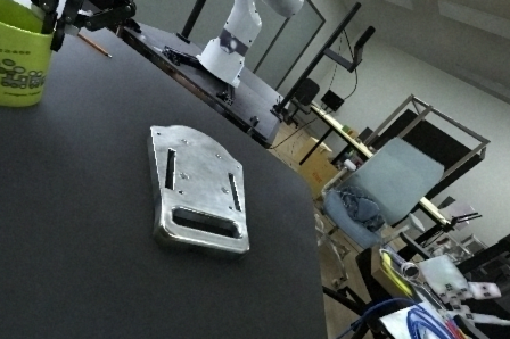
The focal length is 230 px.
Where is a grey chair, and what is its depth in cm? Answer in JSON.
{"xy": [370, 178], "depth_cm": 186.7}
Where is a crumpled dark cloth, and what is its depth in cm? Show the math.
Location: (359, 204)
Endpoints: (344, 187), (378, 229)
Apparent span = sqrt((378 - 344)^2 + (229 - 187)^2) = 54 px
Physical span: about 37.4 cm
Depth = focal length * physical span / apparent span = 230 * 37.4 / 54 = 159.3 cm
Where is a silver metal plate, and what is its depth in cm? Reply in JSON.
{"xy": [200, 158], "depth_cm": 41.2}
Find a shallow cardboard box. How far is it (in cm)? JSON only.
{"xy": [393, 275], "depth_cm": 114.9}
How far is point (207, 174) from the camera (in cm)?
38.7
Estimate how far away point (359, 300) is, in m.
1.492
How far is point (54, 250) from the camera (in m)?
0.196
